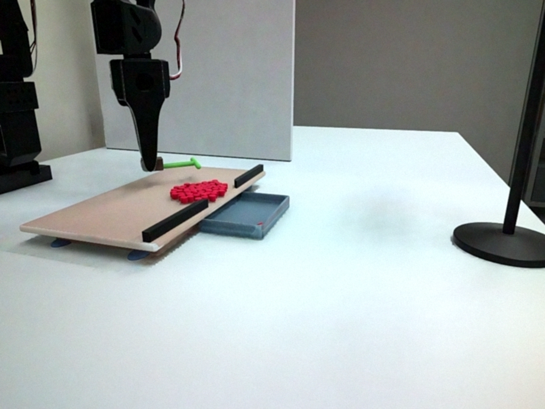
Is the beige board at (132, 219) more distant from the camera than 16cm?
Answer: Yes.
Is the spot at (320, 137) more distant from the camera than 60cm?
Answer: Yes.
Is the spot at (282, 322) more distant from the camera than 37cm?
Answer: No.
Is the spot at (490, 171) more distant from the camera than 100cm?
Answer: No.
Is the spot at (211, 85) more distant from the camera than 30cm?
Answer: Yes.
